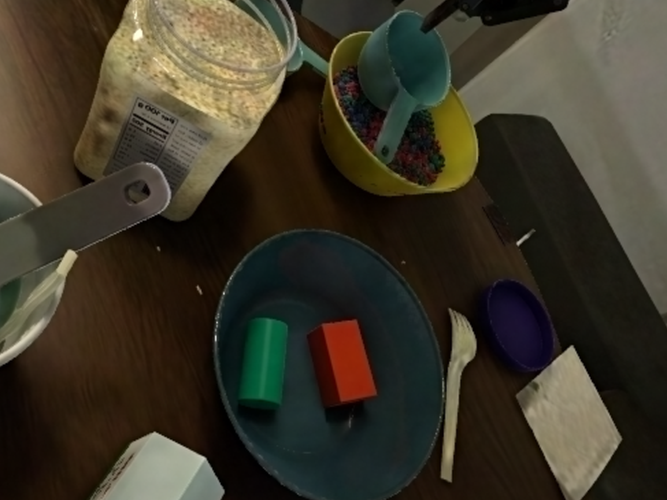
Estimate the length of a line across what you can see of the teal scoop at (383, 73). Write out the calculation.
Real span: about 7.9 cm
Edge pixels: (360, 53), (424, 109)
Span in pixels = sqrt((424 - 360)^2 + (109 - 53)^2) = 85 px
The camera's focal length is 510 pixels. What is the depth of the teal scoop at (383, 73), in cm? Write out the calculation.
Depth = focal length * real span / span in pixels = 510 * 7.9 / 85 = 47.4 cm
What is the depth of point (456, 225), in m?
0.543
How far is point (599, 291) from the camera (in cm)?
124.6
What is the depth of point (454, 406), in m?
0.434
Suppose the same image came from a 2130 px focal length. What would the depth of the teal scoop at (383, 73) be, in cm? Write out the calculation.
Depth = focal length * real span / span in pixels = 2130 * 7.9 / 85 = 198.0 cm
